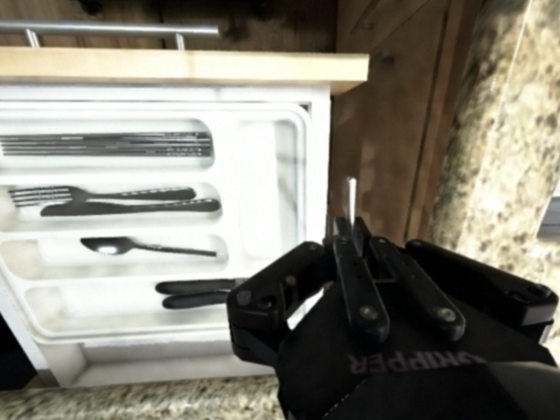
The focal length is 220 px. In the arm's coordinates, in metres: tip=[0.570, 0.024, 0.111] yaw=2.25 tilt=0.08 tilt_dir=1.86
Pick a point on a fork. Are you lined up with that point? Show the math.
Fork: at (77, 197)
Where the gripper would land: (325, 188)
Offset right in the picture ≈ -0.308 m
Offset up in the picture ≈ -0.006 m
Picture right, in the arm's axes = (cos(yaw), sin(yaw)) = (cos(2.25), sin(2.25)) = (-0.628, 0.778)
Picture up, in the arm's axes = (-sin(yaw), cos(yaw)) = (-0.778, -0.628)
Move = offset right × picture right + offset up × picture up = -0.308 × (-0.628, 0.778) + (-0.006) × (-0.778, -0.628) = (0.198, -0.236) m
New position = tip + move = (0.570, 0.024) + (0.198, -0.236) = (0.768, -0.212) m
Distance to move = √(0.198² + (-0.236)²) = 0.308 m
Lined up (within 0.02 m)? 0.308 ≥ 0.02, so no
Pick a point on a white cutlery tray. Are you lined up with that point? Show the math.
White cutlery tray: at (267, 174)
Where the gripper would land: (325, 188)
Offset right in the picture ≈ -0.072 m
Offset up in the picture ≈ 0.016 m
Picture right, in the arm's axes = (cos(yaw), sin(yaw)) = (cos(2.25), sin(2.25)) = (-0.628, 0.778)
Picture up, in the arm's axes = (-sin(yaw), cos(yaw)) = (-0.778, -0.628)
Move = offset right × picture right + offset up × picture up = -0.072 × (-0.628, 0.778) + 0.016 × (-0.778, -0.628) = (0.033, -0.066) m
New position = tip + move = (0.570, 0.024) + (0.033, -0.066) = (0.603, -0.042) m
Distance to move = √(0.033² + (-0.066)²) = 0.074 m
Lined up (within 0.02 m)? 0.074 ≥ 0.02, so no
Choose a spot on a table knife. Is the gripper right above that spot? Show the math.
Table knife: at (65, 211)
Where the gripper would land: (325, 188)
Offset right in the picture ≈ -0.329 m
Offset up in the picture ≈ -0.024 m
Picture right, in the arm's axes = (cos(yaw), sin(yaw)) = (cos(2.25), sin(2.25)) = (-0.628, 0.778)
Picture up, in the arm's axes = (-sin(yaw), cos(yaw)) = (-0.778, -0.628)
Move = offset right × picture right + offset up × picture up = -0.329 × (-0.628, 0.778) + (-0.024) × (-0.778, -0.628) = (0.225, -0.241) m
New position = tip + move = (0.570, 0.024) + (0.225, -0.241) = (0.795, -0.217) m
Distance to move = √(0.225² + (-0.241)²) = 0.330 m
Lined up (within 0.02 m)? 0.330 ≥ 0.02, so no
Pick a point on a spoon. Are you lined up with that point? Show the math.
Spoon: at (98, 246)
Where the gripper would land: (325, 188)
Offset right in the picture ≈ -0.301 m
Offset up in the picture ≈ -0.074 m
Picture right, in the arm's axes = (cos(yaw), sin(yaw)) = (cos(2.25), sin(2.25)) = (-0.628, 0.778)
Picture up, in the arm's axes = (-sin(yaw), cos(yaw)) = (-0.778, -0.628)
Move = offset right × picture right + offset up × picture up = -0.301 × (-0.628, 0.778) + (-0.074) × (-0.778, -0.628) = (0.247, -0.188) m
New position = tip + move = (0.570, 0.024) + (0.247, -0.188) = (0.817, -0.164) m
Distance to move = √(0.247² + (-0.188)²) = 0.310 m
Lined up (within 0.02 m)? 0.310 ≥ 0.02, so no
